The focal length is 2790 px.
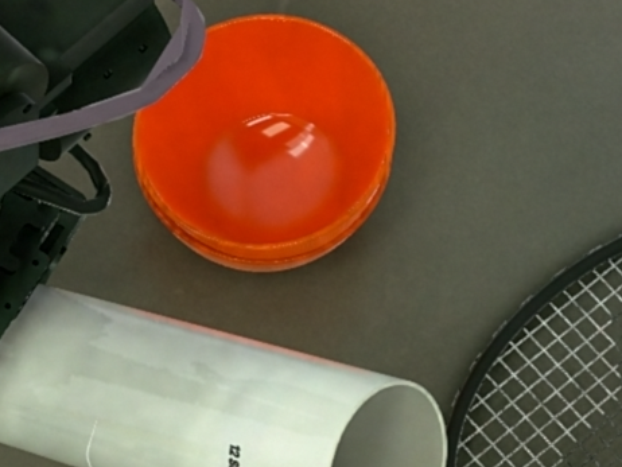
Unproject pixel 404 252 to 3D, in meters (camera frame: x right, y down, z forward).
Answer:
(0.044, 0.009, 1.301)

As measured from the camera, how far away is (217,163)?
1.292m

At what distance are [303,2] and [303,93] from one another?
7.7 cm

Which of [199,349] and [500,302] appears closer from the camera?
[199,349]

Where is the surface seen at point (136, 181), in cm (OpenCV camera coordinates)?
(-8.2, -2.5, 131.1)

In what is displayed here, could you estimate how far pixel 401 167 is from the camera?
1.318 meters

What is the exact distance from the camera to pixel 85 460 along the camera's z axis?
103.8 centimetres

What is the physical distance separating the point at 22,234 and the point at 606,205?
1.180ft

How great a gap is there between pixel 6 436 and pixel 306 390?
156mm

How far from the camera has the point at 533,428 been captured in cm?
127.1

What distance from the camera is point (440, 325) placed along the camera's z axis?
50.72 inches

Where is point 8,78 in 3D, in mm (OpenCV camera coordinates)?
(-95, -48, 873)

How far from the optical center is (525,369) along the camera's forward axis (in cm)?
128.1

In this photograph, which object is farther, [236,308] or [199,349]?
[236,308]

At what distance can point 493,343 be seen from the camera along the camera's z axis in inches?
50.04

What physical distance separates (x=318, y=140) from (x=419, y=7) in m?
0.100

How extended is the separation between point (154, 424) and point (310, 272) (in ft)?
1.002

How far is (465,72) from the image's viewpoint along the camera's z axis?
1338 mm

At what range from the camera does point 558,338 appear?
1278 millimetres

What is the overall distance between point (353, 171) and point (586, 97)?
0.131m
